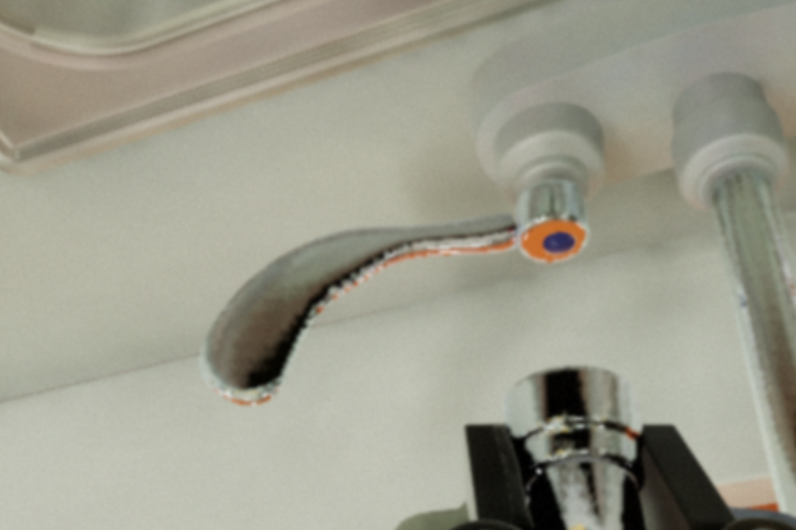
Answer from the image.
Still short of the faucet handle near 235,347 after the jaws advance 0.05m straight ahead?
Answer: yes
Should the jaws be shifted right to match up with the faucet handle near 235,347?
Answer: no
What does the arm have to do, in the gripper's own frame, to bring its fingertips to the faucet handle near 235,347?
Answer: 0.075m to the left, 0.015m down, 0.114m forward
